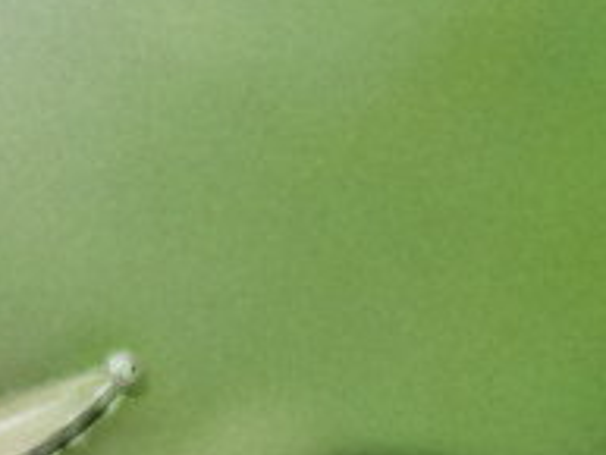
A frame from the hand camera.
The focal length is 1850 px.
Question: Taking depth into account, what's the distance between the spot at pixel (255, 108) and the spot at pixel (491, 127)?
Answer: Straight-line distance, the spot at pixel (255, 108) to the spot at pixel (491, 127): 0.016 m.

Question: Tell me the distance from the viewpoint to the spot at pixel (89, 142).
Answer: In this image, the depth of the spot at pixel (89, 142) is roughly 0.121 m.

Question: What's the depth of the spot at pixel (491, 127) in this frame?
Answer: The spot at pixel (491, 127) is at a depth of 0.123 m.

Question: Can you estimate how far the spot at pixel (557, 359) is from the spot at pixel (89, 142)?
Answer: The direct distance between the spot at pixel (89, 142) and the spot at pixel (557, 359) works out to 0.034 m.

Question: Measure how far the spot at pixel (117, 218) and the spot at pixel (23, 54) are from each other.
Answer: The straight-line distance between the spot at pixel (117, 218) and the spot at pixel (23, 54) is 0.012 m.

